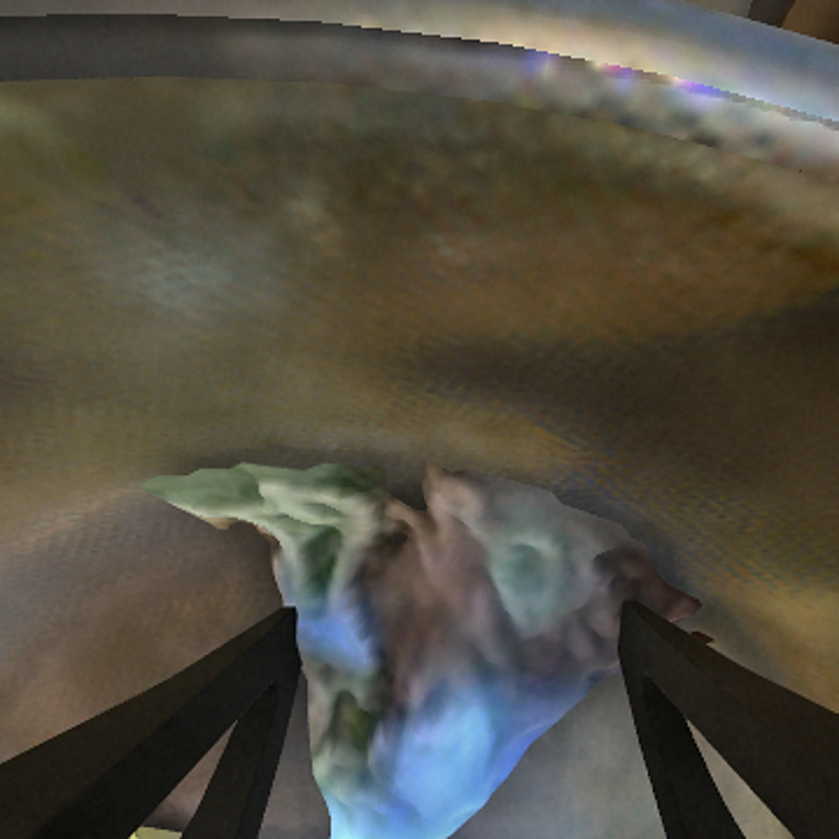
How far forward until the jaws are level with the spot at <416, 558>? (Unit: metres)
0.010
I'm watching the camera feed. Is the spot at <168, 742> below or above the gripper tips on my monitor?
below
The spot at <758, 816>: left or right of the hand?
right
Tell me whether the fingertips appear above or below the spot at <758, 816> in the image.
above
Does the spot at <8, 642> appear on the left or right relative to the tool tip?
left
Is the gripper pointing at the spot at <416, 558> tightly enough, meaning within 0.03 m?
yes
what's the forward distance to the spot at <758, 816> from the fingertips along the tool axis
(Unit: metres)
0.006
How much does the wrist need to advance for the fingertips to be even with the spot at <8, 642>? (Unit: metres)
0.005
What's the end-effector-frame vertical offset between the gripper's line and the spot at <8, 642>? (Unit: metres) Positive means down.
+0.007
